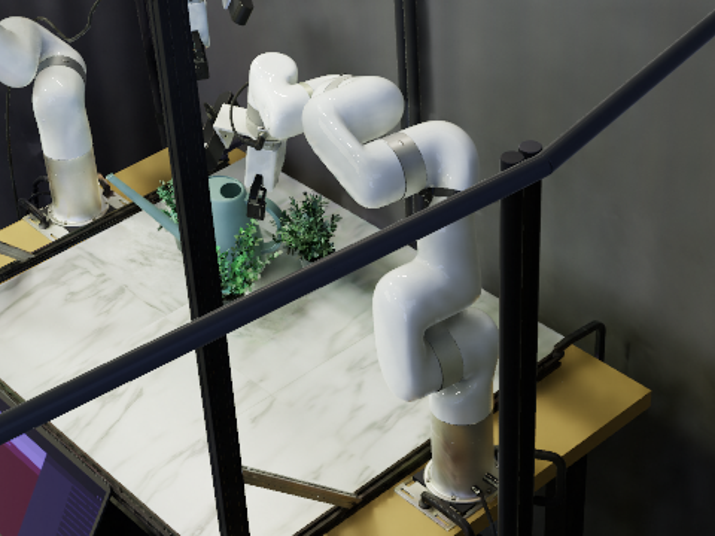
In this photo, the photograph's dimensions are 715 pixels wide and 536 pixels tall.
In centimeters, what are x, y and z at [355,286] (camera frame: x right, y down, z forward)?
(-0.4, 3.4, 284.3)

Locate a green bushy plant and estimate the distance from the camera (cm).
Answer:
(307, 237), 278.9 cm

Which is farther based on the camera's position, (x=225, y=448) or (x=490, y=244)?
(x=490, y=244)

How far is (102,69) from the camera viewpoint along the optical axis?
11.408ft

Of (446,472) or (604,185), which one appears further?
(604,185)

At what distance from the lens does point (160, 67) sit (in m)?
1.746

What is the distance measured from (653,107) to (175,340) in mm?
1392

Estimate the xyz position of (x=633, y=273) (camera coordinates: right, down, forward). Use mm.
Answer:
(471, 9, 2635)

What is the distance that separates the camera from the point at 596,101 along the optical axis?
250.6cm

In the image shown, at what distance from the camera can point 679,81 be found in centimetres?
236.9

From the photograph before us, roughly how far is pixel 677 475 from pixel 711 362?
297mm

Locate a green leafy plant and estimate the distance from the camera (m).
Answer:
(228, 295), 2.762 m

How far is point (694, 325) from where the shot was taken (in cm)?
259.8

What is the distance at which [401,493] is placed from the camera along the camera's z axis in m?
2.405

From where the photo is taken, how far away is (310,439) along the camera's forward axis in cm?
251.7

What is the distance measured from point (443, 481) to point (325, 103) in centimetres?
62.9

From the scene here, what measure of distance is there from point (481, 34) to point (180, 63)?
3.190 feet

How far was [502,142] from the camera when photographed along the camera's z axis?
8.865 ft

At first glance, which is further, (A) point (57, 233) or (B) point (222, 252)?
(A) point (57, 233)
